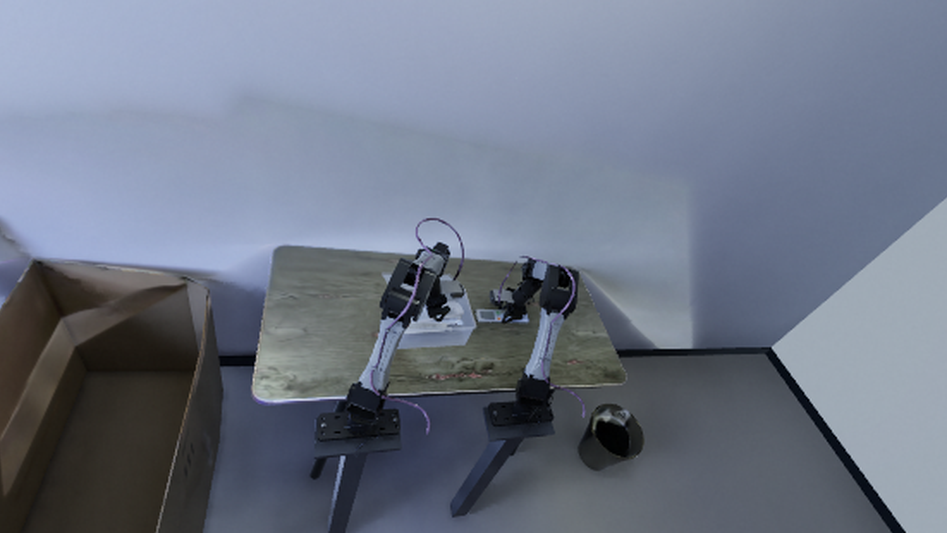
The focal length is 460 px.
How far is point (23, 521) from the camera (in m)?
1.40
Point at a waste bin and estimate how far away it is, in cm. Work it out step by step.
Location: (604, 432)
Edges: (584, 463), (632, 416)
Size in pixels = √((632 - 584)² + (463 - 416)²) = 67 px
True size ≈ 32.1 cm
Depth = focal length × true size / size in pixels = 460 × 32.1 / 67 = 220.4 cm
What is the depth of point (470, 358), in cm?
150.2
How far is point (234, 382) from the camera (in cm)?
192.2
